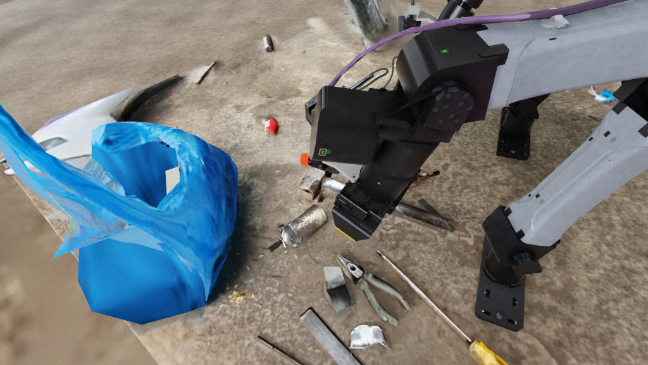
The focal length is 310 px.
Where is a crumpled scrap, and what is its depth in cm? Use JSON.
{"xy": [362, 331], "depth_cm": 51.6}
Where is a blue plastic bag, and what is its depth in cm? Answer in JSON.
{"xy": [163, 194], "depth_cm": 71.5}
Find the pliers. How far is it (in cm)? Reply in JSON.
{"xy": [347, 265], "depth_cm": 59.6}
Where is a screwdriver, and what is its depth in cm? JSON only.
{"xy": [482, 352], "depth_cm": 46.7}
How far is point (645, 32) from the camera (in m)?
0.233
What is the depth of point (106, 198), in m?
0.343
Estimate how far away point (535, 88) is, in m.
0.261
